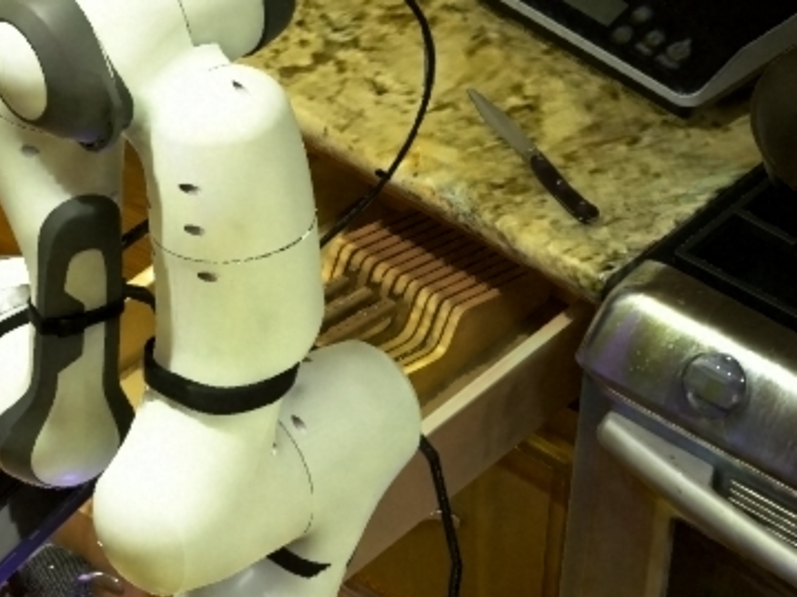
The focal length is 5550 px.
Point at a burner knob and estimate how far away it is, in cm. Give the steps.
Position in the image: (720, 382)
Edge pixels: (714, 353), (714, 419)
Apparent span = 419 - 353 = 66 px
Physical span ≈ 5.0 cm
Distance = focal length * physical span / apparent span = 5550 * 5.0 / 66 = 420.5 cm
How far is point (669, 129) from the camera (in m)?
4.428
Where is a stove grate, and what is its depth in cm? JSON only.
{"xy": [771, 231], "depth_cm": 428.9}
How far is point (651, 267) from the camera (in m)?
4.267
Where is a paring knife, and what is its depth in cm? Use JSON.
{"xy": [560, 189], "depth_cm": 434.8}
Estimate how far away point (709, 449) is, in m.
4.234
